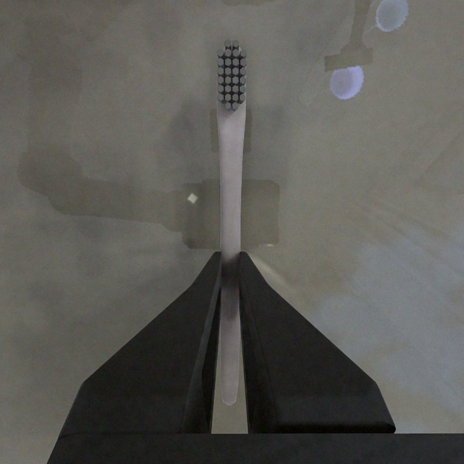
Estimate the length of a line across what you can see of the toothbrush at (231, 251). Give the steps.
Real span ~ 17.1 cm
Edges: (231, 43), (231, 404)
Span in pixels = 404 - 43 = 361 px
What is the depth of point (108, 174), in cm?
13.6
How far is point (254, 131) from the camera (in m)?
0.129
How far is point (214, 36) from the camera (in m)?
0.115
